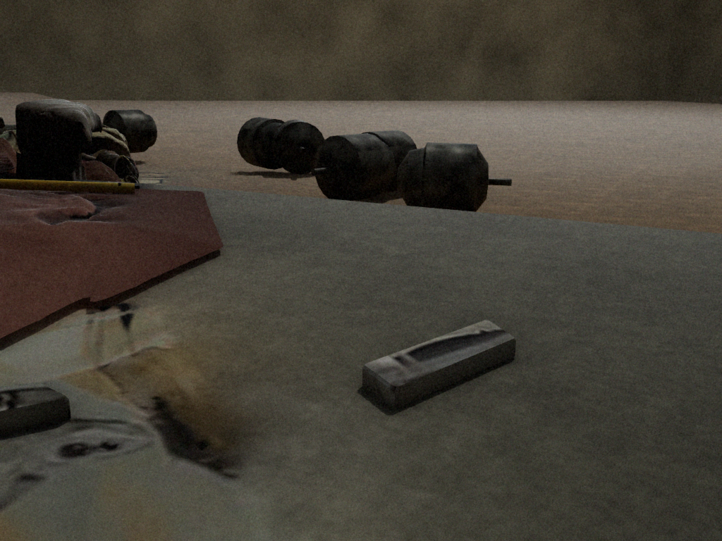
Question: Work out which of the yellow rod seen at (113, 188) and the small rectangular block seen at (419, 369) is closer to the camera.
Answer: the small rectangular block

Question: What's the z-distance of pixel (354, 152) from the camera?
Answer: around 107.2 cm

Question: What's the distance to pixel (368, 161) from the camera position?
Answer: around 108.1 cm

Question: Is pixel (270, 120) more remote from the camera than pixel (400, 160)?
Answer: yes

